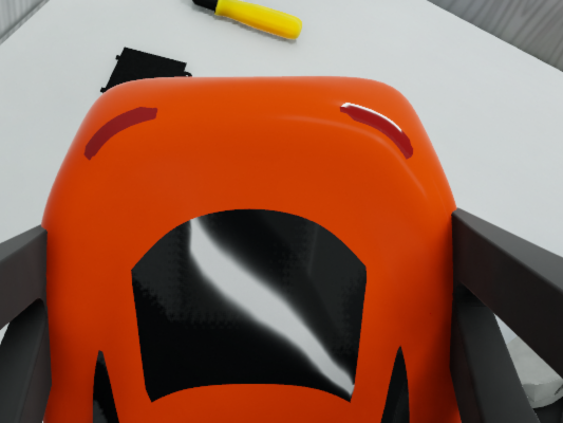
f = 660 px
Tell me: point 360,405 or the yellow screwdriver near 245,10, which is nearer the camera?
point 360,405

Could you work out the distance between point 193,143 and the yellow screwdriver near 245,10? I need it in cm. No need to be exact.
45 centimeters

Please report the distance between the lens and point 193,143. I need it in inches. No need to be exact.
4 inches

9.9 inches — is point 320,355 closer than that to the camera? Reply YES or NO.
YES

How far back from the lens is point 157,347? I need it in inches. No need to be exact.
4 inches

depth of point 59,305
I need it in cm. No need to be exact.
11 centimeters

